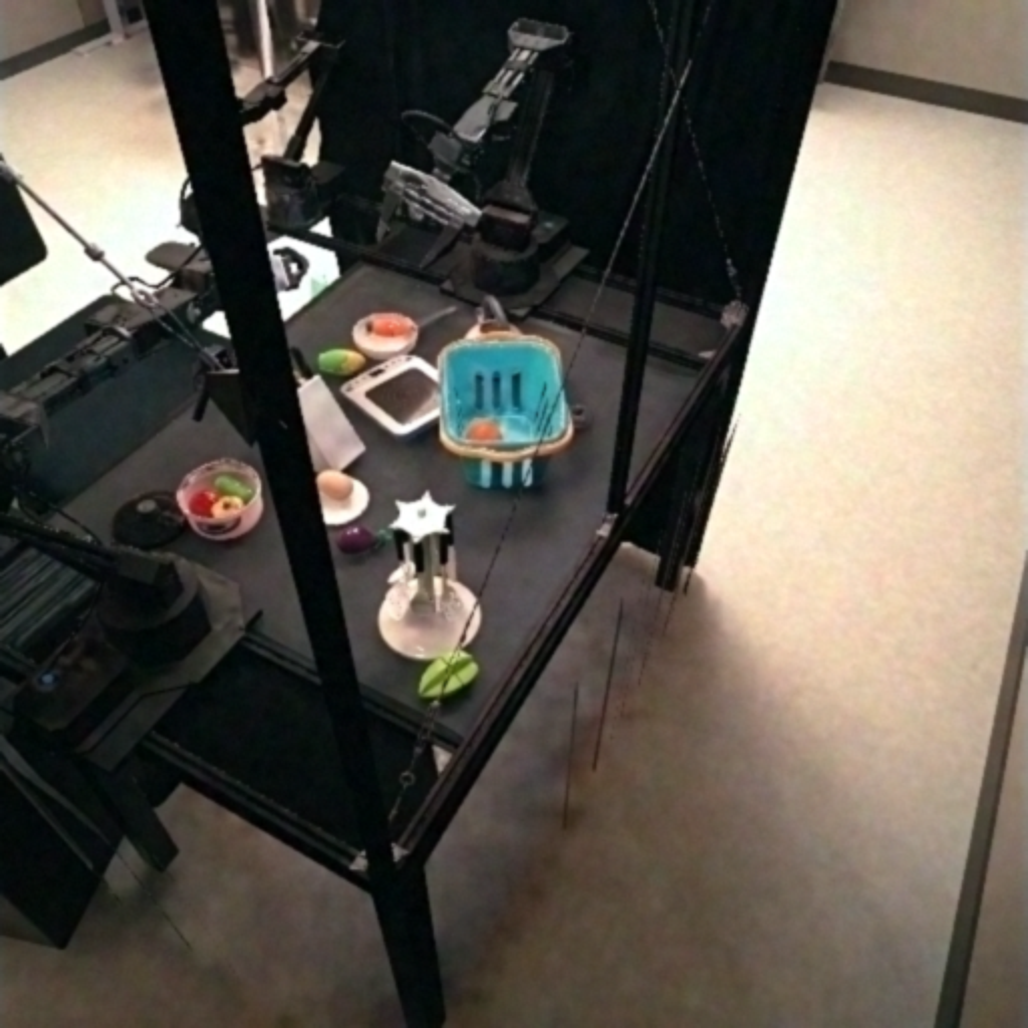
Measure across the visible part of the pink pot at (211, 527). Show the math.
Real span ≈ 11.4 cm
Edges: (184, 512), (260, 487)
Span in pixels = √((260 - 184)² + (512 - 487)²) = 80 px
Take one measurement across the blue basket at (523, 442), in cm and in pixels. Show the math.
Real span ≈ 26.0 cm
Edges: (502, 331), (508, 489)
Span in pixels = √((508 - 502)² + (489 - 331)²) = 158 px
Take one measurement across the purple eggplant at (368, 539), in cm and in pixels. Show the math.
Real span ≈ 7.9 cm
Edges: (335, 539), (391, 539)
Span in pixels = 391 - 335 = 56 px
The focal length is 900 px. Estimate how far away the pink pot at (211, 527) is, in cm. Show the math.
Distance from the camera = focal length × real span / span in pixels = 900 × 11.4 / 80 = 128.2 cm
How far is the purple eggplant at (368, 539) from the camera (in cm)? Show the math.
Distance from the camera = focal length × real span / span in pixels = 900 × 7.9 / 56 = 127.0 cm
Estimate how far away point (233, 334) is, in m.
0.449
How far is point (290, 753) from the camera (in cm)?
108.0
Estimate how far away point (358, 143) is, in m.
1.926
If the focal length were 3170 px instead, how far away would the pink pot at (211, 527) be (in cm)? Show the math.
Distance from the camera = focal length × real span / span in pixels = 3170 × 11.4 / 80 = 451.7 cm
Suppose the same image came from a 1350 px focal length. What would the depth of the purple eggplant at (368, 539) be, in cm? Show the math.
Distance from the camera = focal length × real span / span in pixels = 1350 × 7.9 / 56 = 190.4 cm
